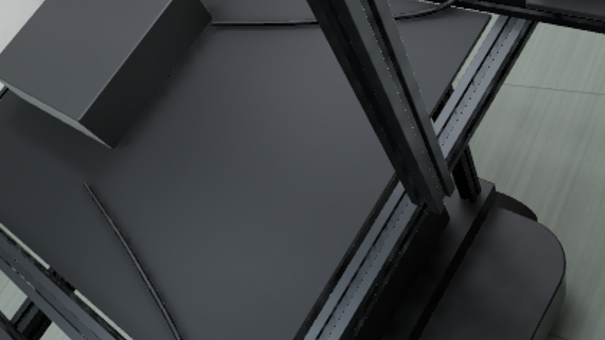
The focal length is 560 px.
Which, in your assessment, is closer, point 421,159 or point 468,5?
point 421,159

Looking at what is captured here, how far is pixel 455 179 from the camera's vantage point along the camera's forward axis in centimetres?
103.6

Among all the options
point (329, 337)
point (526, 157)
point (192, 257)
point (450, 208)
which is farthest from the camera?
point (526, 157)

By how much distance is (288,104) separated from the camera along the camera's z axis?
0.65m

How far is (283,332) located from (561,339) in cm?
81.7

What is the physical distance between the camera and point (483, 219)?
111.7 centimetres

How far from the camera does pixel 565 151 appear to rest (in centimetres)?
133.0

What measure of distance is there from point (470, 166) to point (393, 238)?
52.5 centimetres

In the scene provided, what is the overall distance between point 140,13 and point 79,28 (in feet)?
0.34

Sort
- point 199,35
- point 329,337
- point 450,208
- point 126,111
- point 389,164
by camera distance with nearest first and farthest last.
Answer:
point 329,337, point 389,164, point 126,111, point 199,35, point 450,208

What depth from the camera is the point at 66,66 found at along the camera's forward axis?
28.87 inches

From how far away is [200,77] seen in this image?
2.386 ft

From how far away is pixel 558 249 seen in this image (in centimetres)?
104.6

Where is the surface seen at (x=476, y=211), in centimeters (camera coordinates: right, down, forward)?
(32.9, 7.8, 108.2)

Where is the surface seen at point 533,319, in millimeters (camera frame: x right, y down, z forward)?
(407, 263, 1006)

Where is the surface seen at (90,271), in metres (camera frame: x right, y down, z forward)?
(-0.245, 0.117, 0.640)

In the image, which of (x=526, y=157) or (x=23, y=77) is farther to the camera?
(x=526, y=157)

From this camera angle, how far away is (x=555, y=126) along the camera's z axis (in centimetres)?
137.8

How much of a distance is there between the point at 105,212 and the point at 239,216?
0.18 m

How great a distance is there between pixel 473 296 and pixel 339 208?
613 millimetres

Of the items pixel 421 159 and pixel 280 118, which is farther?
pixel 280 118

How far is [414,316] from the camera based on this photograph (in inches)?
40.57

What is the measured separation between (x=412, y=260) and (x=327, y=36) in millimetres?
734
